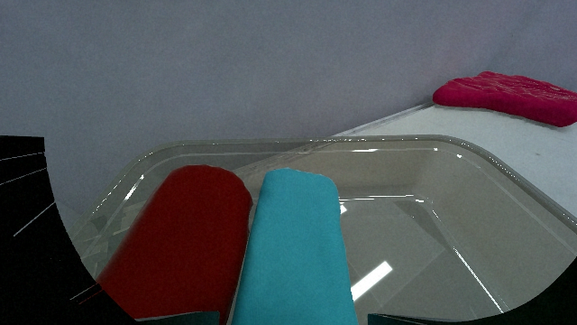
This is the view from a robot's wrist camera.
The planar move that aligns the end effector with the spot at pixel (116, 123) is 0.22 m left and 0.12 m up.
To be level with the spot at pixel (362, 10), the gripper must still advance 0.22 m.
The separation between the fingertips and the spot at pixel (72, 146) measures 0.32 m.
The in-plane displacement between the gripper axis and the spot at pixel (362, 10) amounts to 0.12 m right and 0.32 m up.
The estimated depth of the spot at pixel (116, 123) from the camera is 0.23 m.
